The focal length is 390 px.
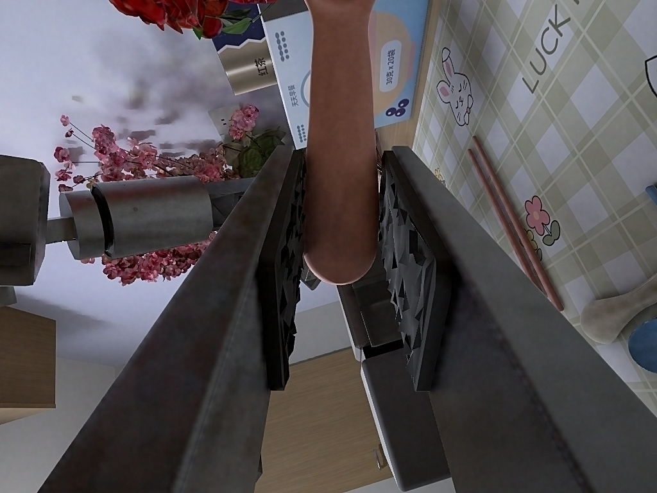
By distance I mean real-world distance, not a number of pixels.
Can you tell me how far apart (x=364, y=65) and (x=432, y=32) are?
0.55 metres

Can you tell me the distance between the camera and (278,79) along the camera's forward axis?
0.59 metres

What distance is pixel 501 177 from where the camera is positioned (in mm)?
444

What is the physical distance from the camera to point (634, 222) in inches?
11.03

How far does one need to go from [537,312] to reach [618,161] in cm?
31.6

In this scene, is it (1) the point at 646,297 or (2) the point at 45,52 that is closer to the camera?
(1) the point at 646,297

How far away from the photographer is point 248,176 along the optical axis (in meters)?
1.05

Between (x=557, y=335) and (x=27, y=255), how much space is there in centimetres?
15.4

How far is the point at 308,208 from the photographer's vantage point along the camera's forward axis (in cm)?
8.9

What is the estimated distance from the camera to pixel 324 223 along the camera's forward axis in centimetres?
8.8

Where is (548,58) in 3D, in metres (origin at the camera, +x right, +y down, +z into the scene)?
(0.181, -0.154, 0.317)

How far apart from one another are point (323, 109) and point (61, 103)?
1.04 meters

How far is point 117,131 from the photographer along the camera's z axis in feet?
3.25

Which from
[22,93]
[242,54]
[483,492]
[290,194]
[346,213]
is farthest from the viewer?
[22,93]

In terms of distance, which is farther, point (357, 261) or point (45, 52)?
point (45, 52)

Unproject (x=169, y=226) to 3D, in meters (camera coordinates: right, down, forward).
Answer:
(-0.149, -0.018, 0.362)

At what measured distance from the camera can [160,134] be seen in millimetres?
1039
